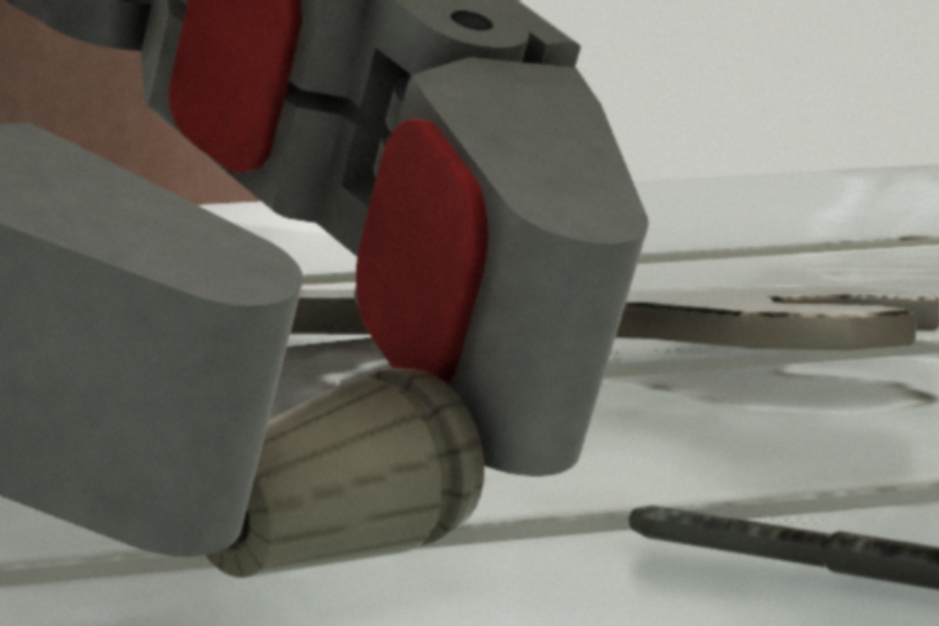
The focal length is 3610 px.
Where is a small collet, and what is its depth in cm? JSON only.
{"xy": [404, 488], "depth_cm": 44.4}
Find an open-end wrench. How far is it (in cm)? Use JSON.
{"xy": [660, 316], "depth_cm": 58.4}
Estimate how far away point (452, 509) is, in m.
0.453
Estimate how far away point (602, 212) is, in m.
0.450
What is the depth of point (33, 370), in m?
0.414
